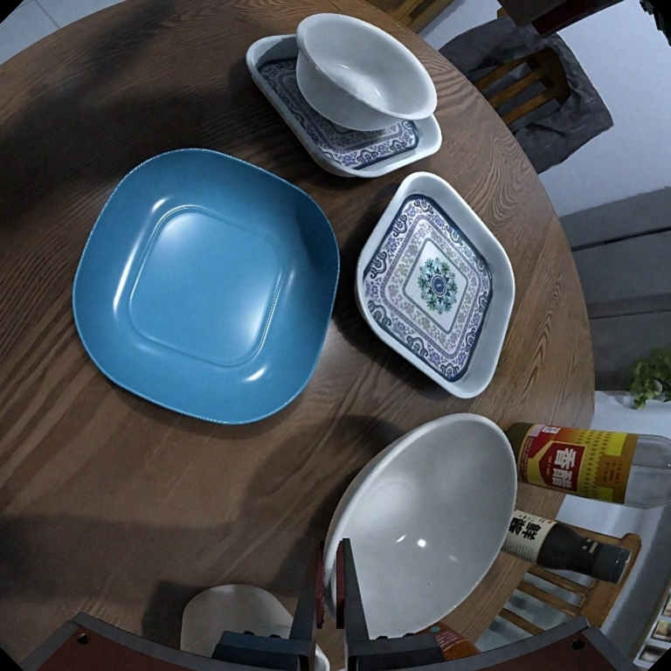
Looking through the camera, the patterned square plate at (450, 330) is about 24 cm away.
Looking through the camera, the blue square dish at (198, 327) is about 16 cm away.
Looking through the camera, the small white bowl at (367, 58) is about 20 cm away.
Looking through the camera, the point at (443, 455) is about 19 cm away.
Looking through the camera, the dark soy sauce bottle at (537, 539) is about 19 cm away.
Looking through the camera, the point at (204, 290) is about 16 cm away.
